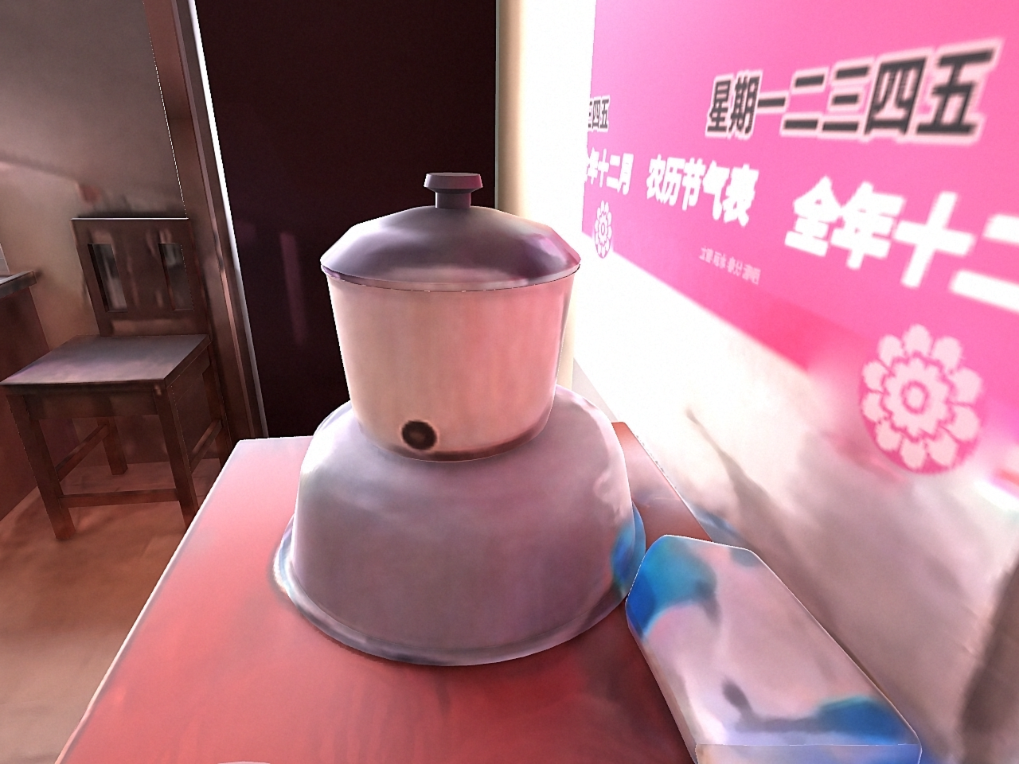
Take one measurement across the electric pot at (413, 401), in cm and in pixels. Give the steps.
True span ≈ 15.1 cm
Edge pixels: (343, 363), (559, 362)
Apparent span = √((559 − 343)² + (363 − 362)²) = 216 px
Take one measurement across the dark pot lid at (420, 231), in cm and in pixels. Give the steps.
True span ≈ 14.1 cm
Edge pixels: (347, 231), (555, 231)
Apparent span = 555 − 347 = 208 px
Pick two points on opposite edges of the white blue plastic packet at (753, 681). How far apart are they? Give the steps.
True span ≈ 10.2 cm
Edge pixels: (685, 743), (819, 623)
Apparent span = √((819 − 685)² + (743 − 623)²) = 180 px
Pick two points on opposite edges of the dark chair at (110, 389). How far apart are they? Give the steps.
True span ≈ 82.7 cm
Edge pixels: (81, 218), (130, 503)
Apparent span = √((130 − 81)² + (503 − 218)²) = 289 px
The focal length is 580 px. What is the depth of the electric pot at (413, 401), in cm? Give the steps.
Depth = focal length × true span / apparent span = 580 × 15.1 / 216 = 40.5 cm
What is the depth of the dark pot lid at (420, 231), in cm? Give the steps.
Depth = focal length × true span / apparent span = 580 × 14.1 / 208 = 39.3 cm
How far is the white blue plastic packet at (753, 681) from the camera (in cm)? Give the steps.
Depth = focal length × true span / apparent span = 580 × 10.2 / 180 = 32.9 cm
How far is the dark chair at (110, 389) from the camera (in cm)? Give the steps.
Depth = focal length × true span / apparent span = 580 × 82.7 / 289 = 166.0 cm
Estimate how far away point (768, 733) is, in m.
0.297
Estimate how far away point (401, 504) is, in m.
0.377
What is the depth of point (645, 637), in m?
0.366
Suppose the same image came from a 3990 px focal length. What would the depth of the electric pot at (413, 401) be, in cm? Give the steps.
Depth = focal length × true span / apparent span = 3990 × 15.1 / 216 = 278.9 cm
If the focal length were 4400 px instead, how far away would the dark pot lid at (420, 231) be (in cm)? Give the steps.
Depth = focal length × true span / apparent span = 4400 × 14.1 / 208 = 298.3 cm
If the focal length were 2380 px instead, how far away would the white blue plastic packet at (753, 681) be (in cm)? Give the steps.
Depth = focal length × true span / apparent span = 2380 × 10.2 / 180 = 134.9 cm
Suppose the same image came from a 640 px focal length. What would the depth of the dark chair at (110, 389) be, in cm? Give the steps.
Depth = focal length × true span / apparent span = 640 × 82.7 / 289 = 183.1 cm
